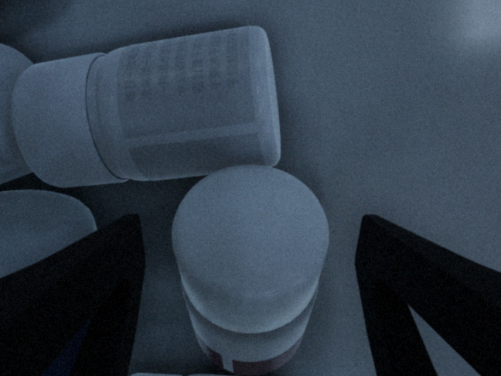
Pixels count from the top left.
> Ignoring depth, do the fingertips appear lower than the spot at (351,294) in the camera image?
nope
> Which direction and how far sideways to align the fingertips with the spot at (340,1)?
2.1 cm to the right
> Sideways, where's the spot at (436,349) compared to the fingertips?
6.0 cm to the right
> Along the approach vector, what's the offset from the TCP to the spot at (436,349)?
roughly 1.2 cm
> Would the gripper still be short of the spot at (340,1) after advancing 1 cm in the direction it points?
yep
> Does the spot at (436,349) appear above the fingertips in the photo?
nope
